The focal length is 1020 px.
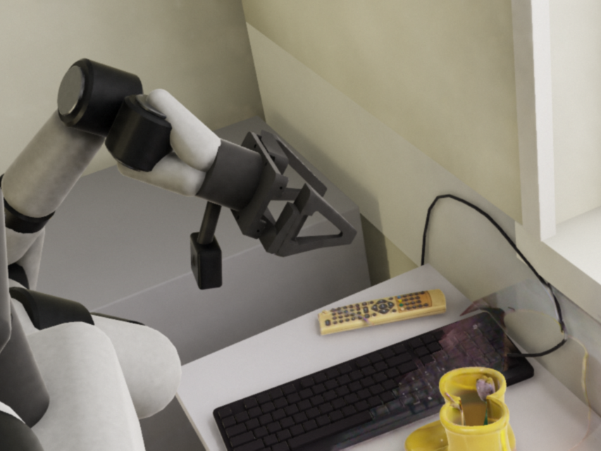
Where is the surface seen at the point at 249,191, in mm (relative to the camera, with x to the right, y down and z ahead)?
(-45, -30, 906)

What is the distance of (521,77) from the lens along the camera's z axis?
3.857ft

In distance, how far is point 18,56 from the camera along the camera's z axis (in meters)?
1.921

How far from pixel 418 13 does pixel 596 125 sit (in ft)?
0.939

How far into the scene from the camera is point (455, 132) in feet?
4.565

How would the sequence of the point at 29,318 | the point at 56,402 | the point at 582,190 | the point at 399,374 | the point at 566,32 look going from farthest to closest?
1. the point at 399,374
2. the point at 582,190
3. the point at 566,32
4. the point at 29,318
5. the point at 56,402

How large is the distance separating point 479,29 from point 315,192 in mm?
454

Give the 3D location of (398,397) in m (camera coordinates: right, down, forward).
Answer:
(0.132, 0.232, 1.365)

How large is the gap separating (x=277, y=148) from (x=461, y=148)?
0.500 m

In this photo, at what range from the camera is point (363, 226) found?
1.880 m

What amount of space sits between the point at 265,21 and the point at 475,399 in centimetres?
98.0

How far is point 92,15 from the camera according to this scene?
194.5cm

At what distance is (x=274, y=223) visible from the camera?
0.912 meters

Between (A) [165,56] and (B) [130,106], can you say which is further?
(A) [165,56]

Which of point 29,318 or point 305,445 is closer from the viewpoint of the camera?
point 29,318

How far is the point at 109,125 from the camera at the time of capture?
92.1cm

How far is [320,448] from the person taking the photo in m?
1.317
